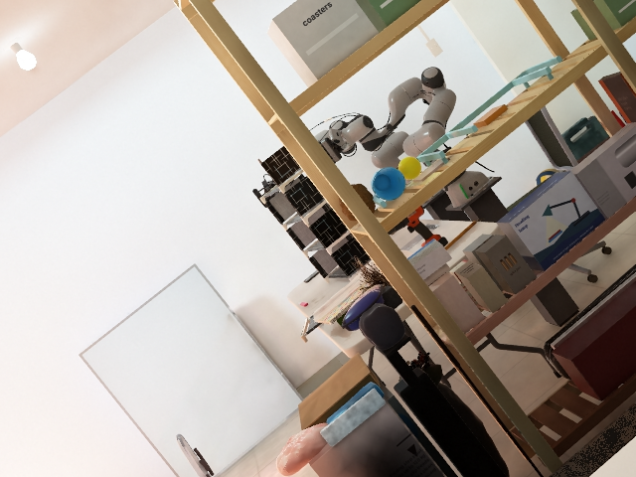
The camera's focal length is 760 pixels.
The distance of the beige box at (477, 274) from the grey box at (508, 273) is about 0.11m.
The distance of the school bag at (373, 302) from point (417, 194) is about 0.39m.
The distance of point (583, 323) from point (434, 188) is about 0.79m.
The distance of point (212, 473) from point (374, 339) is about 0.66m.
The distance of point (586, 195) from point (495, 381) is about 0.68m.
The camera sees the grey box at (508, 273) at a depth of 2.48m.
